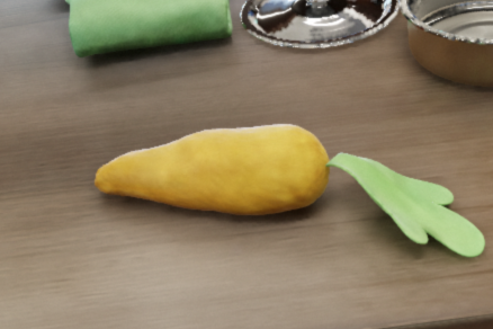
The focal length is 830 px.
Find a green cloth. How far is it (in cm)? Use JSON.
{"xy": [105, 11], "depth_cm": 47.3}
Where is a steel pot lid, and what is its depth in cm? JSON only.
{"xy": [274, 20], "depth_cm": 50.7}
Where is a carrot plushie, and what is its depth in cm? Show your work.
Location: (218, 160)
Endpoints: (290, 210), (304, 129)
Apparent size = sqrt((304 - 290)^2 + (210 - 129)^2) = 82 px
Actual size: about 3.5 cm
Depth = focal length * actual size / apparent size = 830 * 3.5 / 82 = 35.4 cm
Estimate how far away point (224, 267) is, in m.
0.34
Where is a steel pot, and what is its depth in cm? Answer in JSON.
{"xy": [471, 6], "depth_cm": 49.2}
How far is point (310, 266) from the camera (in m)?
0.33
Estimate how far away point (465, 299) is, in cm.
31.1
